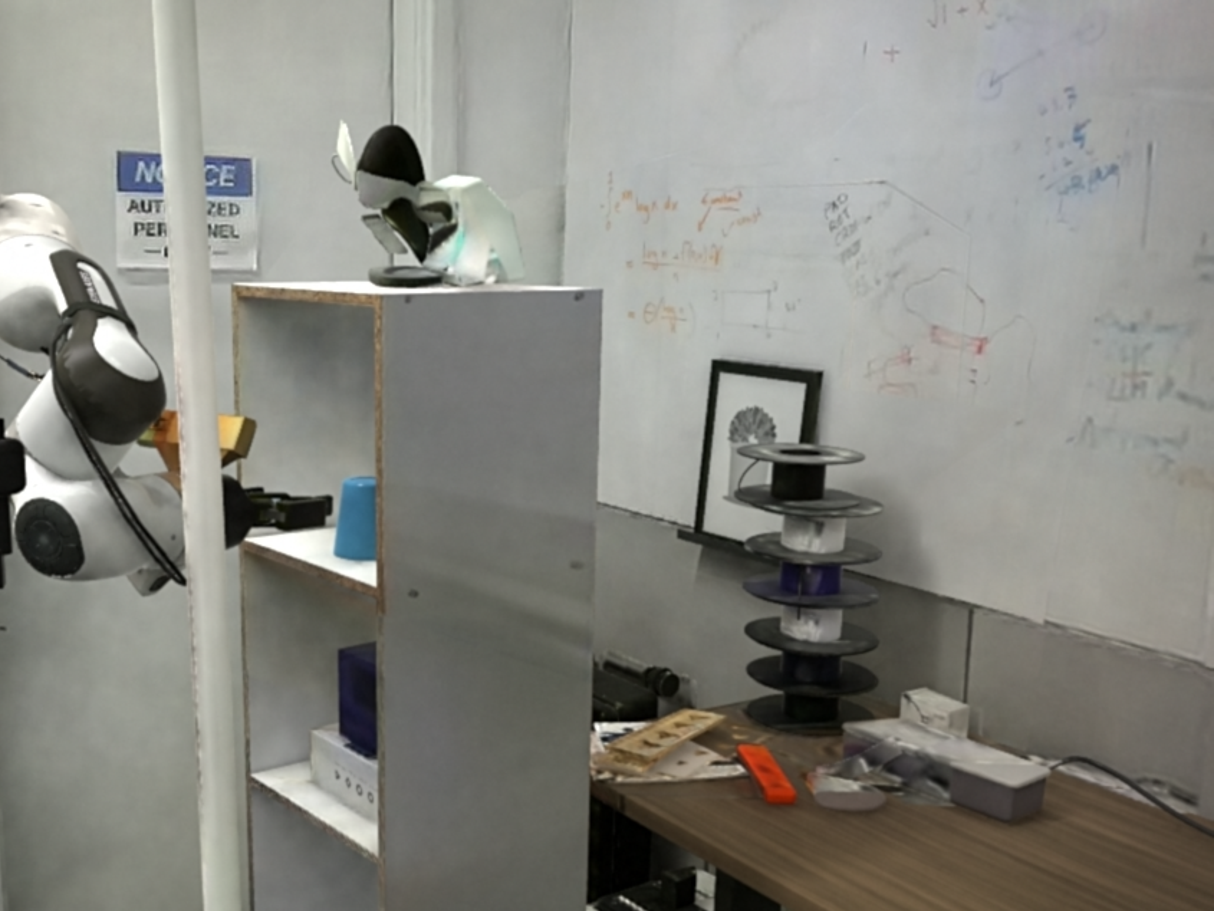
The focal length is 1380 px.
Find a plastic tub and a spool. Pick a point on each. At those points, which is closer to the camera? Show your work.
Plastic tub: pixel (920, 763), depth ≈ 191.3 cm
Spool: pixel (776, 631), depth ≈ 221.5 cm
Comparison: 191.3 < 221.5
Answer: plastic tub
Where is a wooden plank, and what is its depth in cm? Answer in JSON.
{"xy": [650, 749], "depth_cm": 198.3}
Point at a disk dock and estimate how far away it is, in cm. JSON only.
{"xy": [650, 904], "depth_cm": 243.8}
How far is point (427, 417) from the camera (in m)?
1.415
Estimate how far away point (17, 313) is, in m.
1.332
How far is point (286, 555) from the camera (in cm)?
157.3
